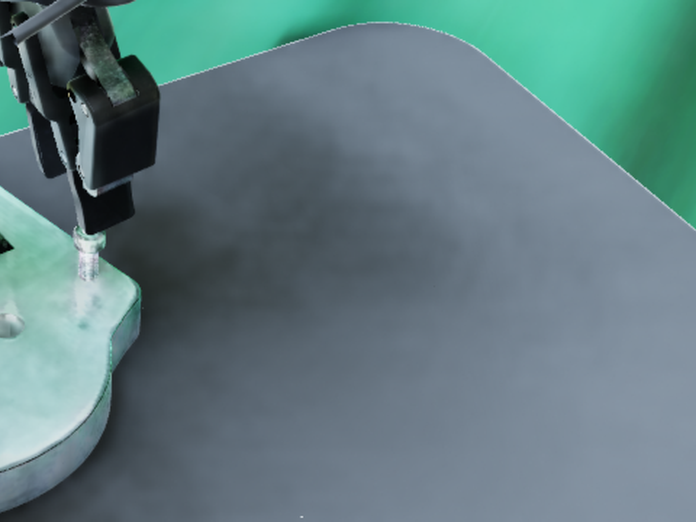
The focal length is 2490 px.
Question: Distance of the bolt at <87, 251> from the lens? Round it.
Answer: 101 centimeters

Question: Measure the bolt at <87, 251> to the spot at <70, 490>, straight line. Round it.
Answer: 11 centimeters

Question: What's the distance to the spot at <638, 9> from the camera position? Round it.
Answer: 124 centimeters

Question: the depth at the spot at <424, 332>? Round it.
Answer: 105 centimeters

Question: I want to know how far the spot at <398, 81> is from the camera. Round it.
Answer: 119 centimeters

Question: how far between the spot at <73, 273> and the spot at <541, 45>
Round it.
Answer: 33 centimeters

